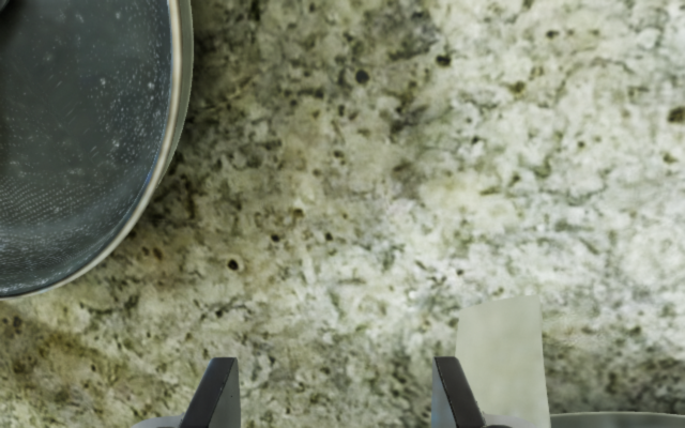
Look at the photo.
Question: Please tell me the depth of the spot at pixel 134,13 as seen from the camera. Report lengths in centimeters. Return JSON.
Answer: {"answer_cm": 28.6}

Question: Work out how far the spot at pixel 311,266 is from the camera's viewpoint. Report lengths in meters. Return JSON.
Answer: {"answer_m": 0.309}

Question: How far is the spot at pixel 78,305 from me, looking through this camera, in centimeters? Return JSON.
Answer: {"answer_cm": 35.4}

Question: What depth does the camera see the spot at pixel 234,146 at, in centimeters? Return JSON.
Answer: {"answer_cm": 29.8}

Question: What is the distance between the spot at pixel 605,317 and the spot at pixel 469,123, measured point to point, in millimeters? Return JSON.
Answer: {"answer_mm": 110}

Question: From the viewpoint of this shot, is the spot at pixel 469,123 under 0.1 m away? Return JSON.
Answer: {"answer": false}

